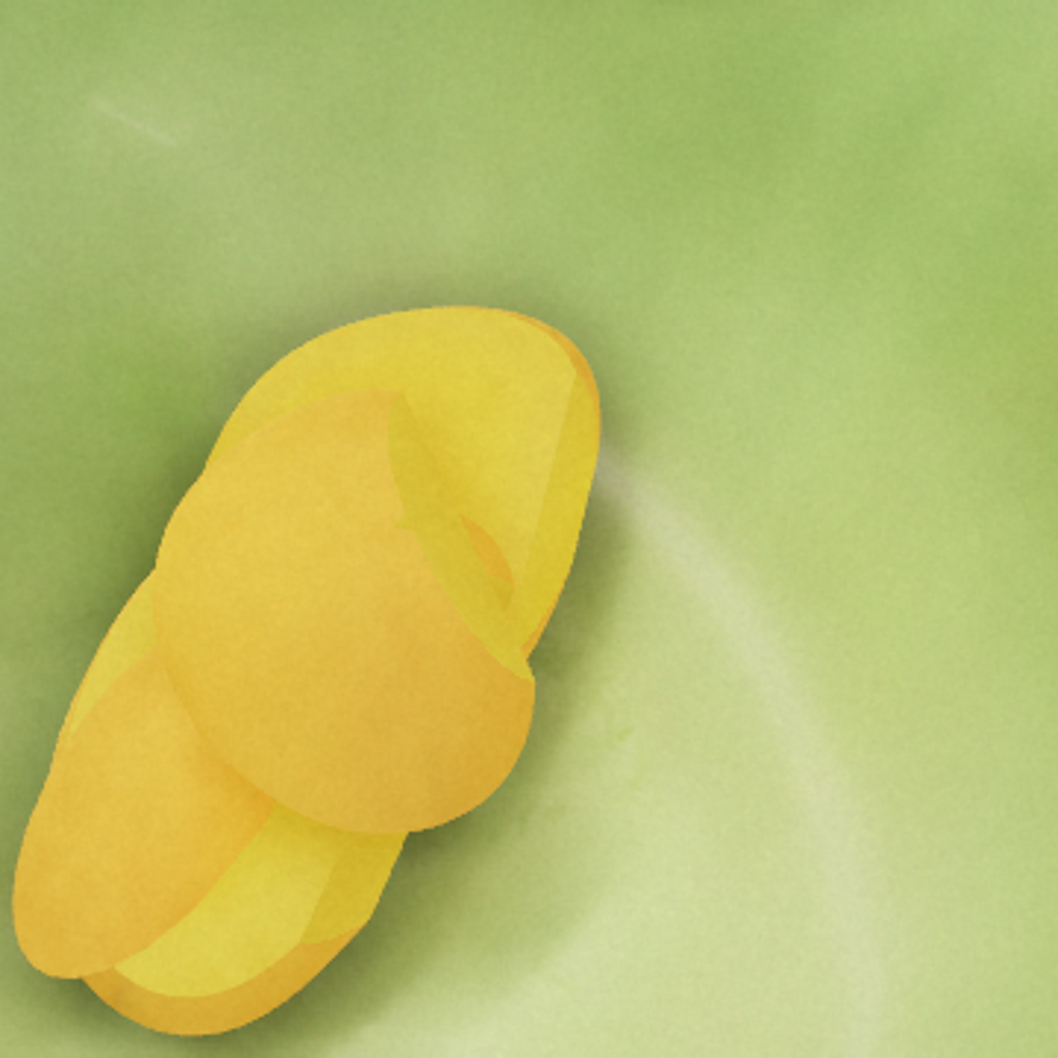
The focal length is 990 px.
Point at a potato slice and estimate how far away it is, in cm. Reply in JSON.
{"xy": [268, 621], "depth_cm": 8.4}
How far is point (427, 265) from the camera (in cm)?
11.5
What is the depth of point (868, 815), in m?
0.084
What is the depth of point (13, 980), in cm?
8.6
